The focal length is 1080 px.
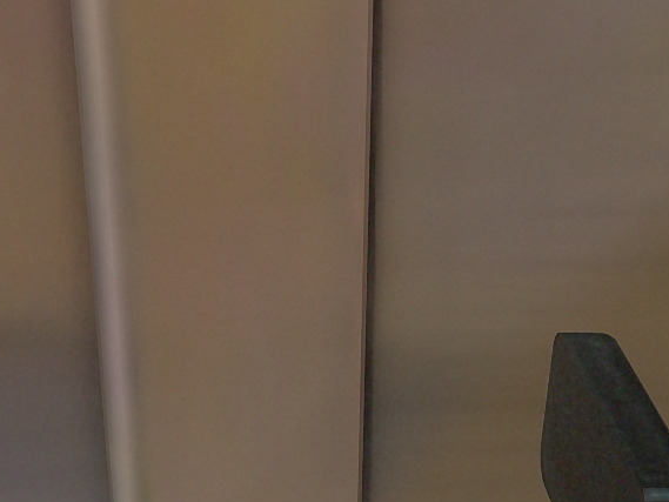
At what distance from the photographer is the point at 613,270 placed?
0.742ft

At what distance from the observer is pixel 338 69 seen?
0.620 feet

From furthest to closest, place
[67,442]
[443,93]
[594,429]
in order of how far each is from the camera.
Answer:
[67,442]
[443,93]
[594,429]

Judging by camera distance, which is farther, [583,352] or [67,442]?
[67,442]

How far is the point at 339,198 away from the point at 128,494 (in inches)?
3.00

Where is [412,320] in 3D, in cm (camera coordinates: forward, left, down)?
(22.8, -1.6, 1.5)

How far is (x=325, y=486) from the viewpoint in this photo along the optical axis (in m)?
0.220

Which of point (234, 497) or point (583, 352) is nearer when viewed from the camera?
point (583, 352)

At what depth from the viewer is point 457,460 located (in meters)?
0.241

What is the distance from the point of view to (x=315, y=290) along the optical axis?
0.204 m

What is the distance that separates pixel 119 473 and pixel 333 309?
5.6 centimetres

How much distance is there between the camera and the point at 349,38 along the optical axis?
0.187 metres

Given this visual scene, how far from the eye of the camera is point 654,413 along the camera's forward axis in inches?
4.69

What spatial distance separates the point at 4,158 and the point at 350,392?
0.270 ft

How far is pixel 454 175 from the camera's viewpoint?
21.7 cm

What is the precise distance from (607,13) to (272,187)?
0.071 metres

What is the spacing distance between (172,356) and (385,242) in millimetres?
49

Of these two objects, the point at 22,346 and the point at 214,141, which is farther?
the point at 22,346

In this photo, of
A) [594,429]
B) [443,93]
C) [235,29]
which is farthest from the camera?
[443,93]

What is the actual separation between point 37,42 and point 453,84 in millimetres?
80

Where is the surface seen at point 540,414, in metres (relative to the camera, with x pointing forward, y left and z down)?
(0.238, -0.044, 0.035)

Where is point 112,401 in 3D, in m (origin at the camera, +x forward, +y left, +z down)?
(0.211, 0.044, 0.030)

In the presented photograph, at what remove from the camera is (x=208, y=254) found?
200 millimetres
